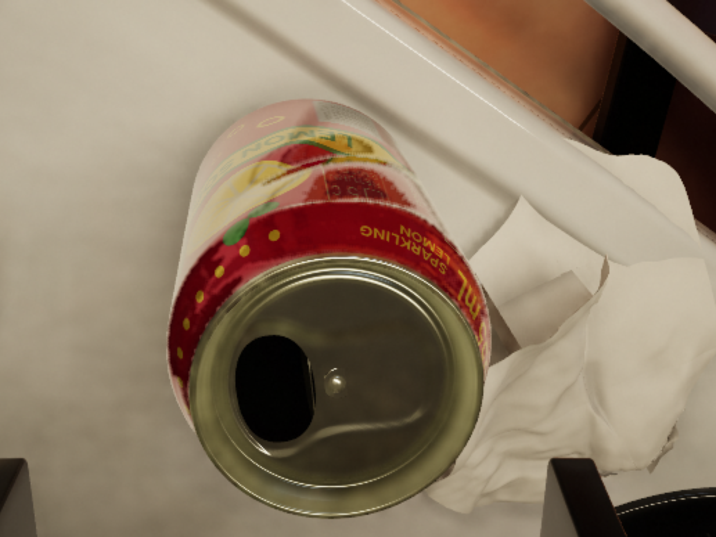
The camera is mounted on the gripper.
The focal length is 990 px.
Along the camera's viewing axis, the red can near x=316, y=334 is 185 millimeters out.
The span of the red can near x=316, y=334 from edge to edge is 63 millimeters.
